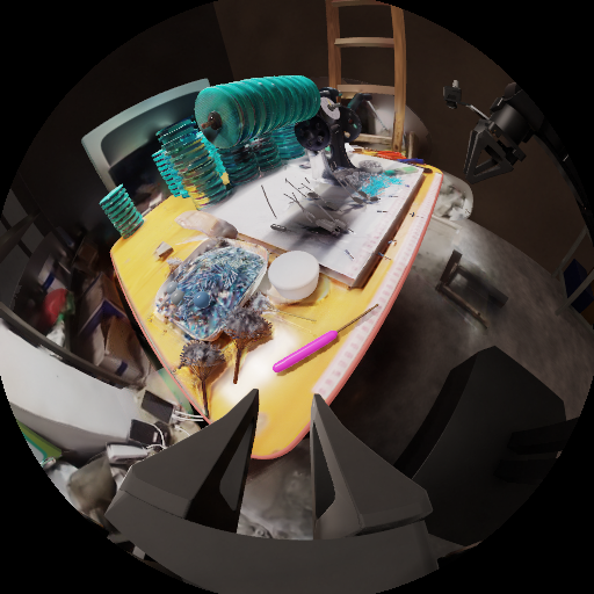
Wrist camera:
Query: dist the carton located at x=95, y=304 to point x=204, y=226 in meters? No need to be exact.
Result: 1.02 meters
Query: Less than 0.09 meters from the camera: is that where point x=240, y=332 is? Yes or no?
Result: No
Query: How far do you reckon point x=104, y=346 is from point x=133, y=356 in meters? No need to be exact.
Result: 0.21 meters
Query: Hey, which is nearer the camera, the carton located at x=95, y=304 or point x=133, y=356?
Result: The carton located at x=95, y=304
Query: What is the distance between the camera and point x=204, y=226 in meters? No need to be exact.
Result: 0.28 meters
